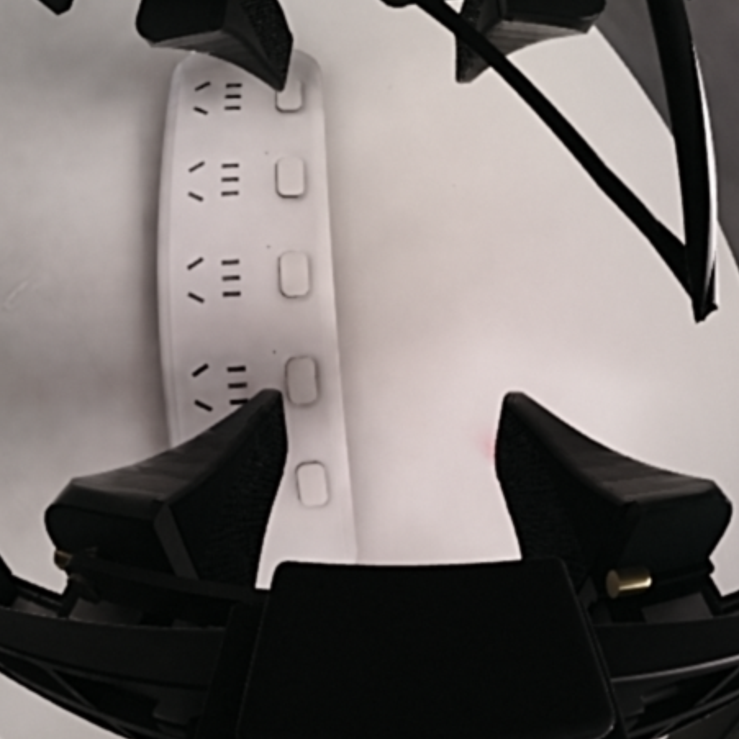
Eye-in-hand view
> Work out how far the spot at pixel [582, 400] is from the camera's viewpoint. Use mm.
Roughly 235 millimeters from the viewpoint.
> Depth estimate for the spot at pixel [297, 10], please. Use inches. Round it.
Looks like 7 inches.
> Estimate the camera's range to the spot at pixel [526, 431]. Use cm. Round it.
Around 9 centimeters.
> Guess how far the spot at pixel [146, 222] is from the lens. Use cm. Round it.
18 centimeters.
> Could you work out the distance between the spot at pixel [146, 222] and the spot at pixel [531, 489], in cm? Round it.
Just about 19 centimeters.
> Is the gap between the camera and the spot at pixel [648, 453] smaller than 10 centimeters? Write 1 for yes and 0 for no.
0
